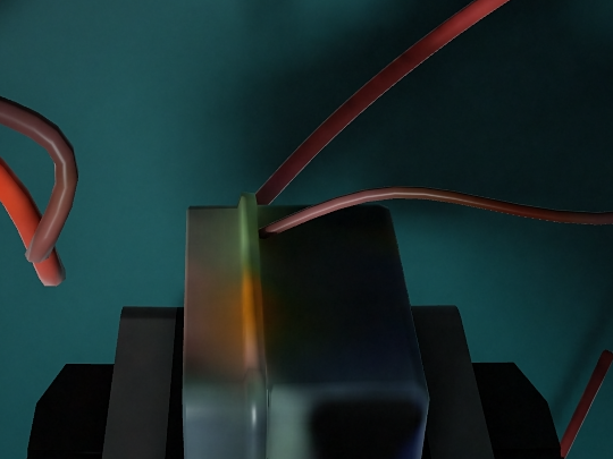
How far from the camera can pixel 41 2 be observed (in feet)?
0.541

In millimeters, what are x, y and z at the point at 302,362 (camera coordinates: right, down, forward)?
(0, 10, 87)

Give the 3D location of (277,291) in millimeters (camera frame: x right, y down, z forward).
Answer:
(-2, 5, 93)

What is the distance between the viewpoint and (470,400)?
100 millimetres

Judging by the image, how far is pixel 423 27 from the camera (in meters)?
0.171

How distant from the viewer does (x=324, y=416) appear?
0.085 metres

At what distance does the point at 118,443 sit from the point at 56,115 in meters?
0.091

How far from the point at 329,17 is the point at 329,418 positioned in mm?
95

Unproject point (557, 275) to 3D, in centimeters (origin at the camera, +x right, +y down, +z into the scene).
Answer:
(4.2, 0.8, 20.0)

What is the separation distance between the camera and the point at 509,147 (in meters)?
0.184

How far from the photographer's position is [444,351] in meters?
0.104

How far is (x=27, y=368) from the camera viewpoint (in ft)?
0.678

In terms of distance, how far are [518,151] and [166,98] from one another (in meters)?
0.054

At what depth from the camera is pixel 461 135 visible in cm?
18.2

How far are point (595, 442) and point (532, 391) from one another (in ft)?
0.414

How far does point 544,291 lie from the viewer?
0.202 metres
